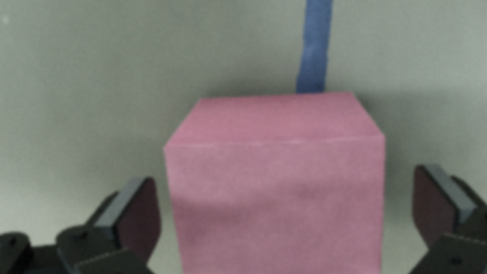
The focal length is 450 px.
Question: Is pixel (320, 36) less than 40 mm from the gripper's fingertips? Yes or no?
Answer: no

Question: left/right + up/down from the gripper axis to pixel (320, 102)
Use millimetres.
Answer: Aiming the tool tip at pixel (320, 102) without moving forward requires 13 mm to the right and 28 mm up.

Question: Please estimate how far pixel (320, 102) lies ahead of the gripper tips along its pointing axis. Use millimetres.
Answer: Looking down the gripper's axis, the fingertips are behind pixel (320, 102) by 12 mm.

